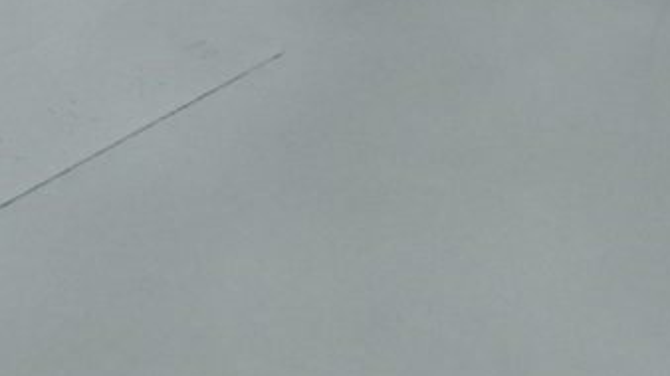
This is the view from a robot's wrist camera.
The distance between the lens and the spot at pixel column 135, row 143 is 16.0 inches.
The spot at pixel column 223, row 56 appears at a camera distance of 17.8 inches.
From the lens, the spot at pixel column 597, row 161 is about 14.9 inches away.
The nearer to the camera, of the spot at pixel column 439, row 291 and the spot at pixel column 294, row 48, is the spot at pixel column 439, row 291.
